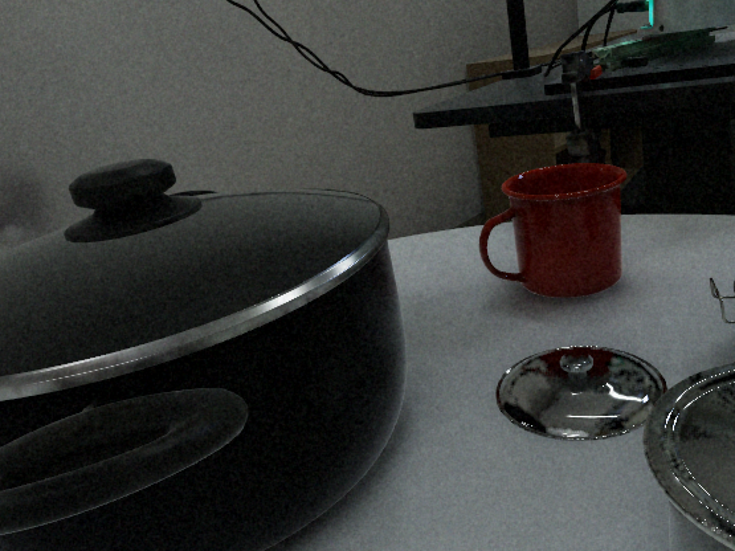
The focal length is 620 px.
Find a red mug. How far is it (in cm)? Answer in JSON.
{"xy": [588, 257], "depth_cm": 44.2}
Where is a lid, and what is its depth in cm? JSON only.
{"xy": [607, 388], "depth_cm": 32.9}
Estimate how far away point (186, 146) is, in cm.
172.4
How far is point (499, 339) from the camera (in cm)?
41.5
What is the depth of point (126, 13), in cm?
156.1
